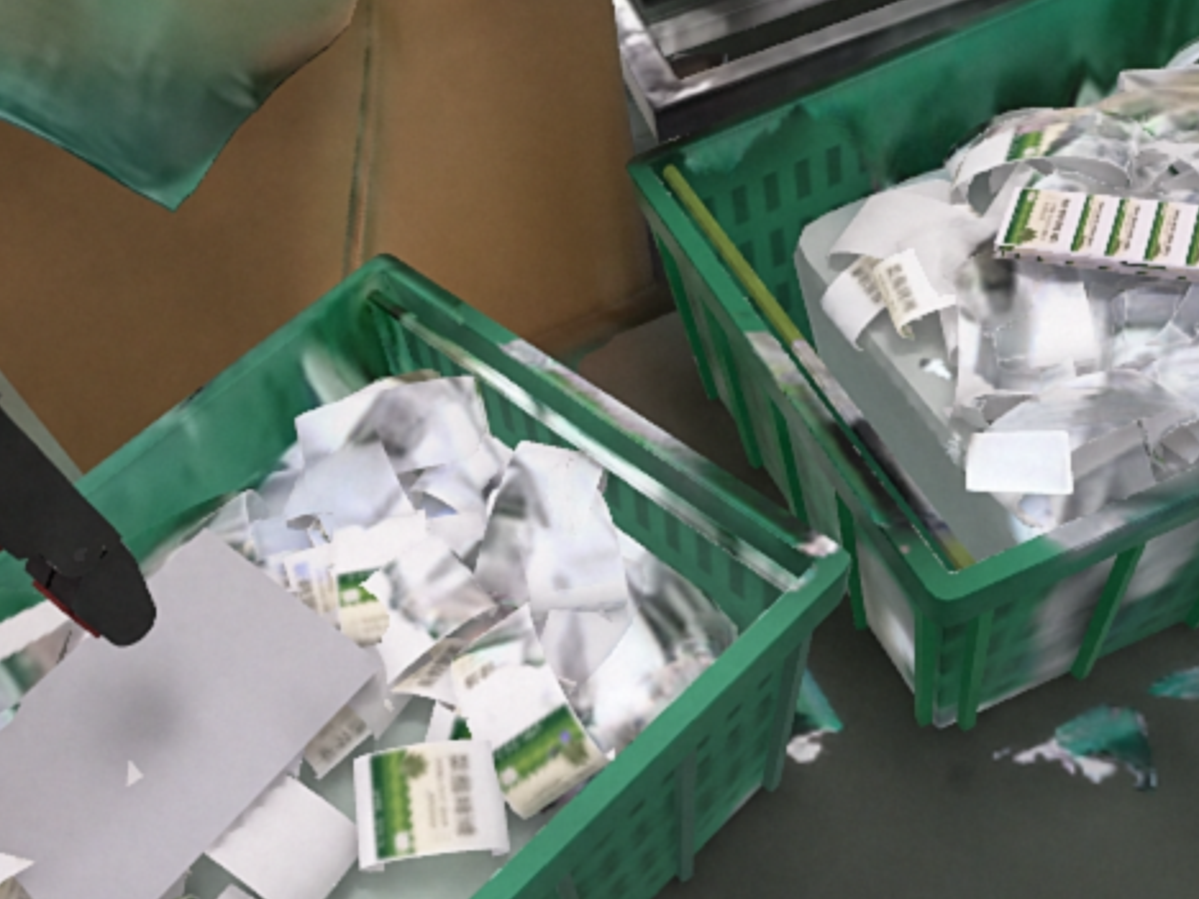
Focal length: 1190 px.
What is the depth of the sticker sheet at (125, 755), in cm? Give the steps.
True size: about 18.3 cm
Opposite edges: (26, 860), (285, 589)
Size in the image = sqrt((285 - 26)^2 + (860 - 589)^2) = 375 px
Depth = focal length * true size / size in the image = 1190 * 18.3 / 375 = 58.1 cm
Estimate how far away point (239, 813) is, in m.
0.570
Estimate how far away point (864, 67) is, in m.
0.810
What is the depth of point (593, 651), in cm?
63.2
